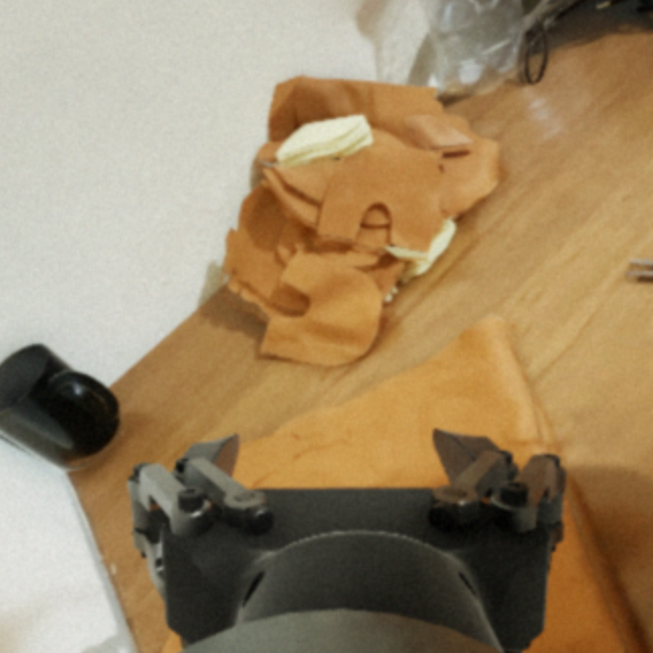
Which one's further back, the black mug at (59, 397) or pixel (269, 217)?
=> Pixel (269, 217).
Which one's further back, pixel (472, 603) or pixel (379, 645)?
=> Pixel (472, 603).
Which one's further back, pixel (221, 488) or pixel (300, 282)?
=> Pixel (300, 282).
